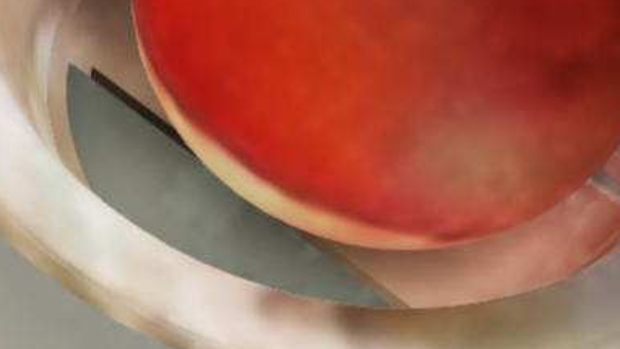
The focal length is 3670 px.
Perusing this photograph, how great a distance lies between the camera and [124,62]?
591mm

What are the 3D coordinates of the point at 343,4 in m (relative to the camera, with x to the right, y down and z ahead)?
(0.005, -0.024, 0.525)

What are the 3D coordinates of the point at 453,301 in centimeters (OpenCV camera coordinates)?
(2.2, 2.0, 57.4)

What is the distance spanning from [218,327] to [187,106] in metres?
0.041

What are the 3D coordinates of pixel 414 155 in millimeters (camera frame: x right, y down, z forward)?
(15, -3, 530)

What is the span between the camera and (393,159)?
531mm

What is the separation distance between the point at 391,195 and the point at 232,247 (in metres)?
0.045

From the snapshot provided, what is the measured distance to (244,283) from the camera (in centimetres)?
52.2

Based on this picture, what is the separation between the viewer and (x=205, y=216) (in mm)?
575

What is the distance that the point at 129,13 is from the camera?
59.6cm

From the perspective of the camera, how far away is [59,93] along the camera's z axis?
1.914ft

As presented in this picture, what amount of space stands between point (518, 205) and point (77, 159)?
7.6 cm

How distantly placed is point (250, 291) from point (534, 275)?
7.2 centimetres

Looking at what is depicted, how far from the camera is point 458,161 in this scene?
53.2 cm

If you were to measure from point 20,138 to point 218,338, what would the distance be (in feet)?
0.140

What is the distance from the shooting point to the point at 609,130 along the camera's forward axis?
1.790ft

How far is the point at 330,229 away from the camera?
21.51 inches

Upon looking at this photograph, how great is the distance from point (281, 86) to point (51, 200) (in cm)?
3.7
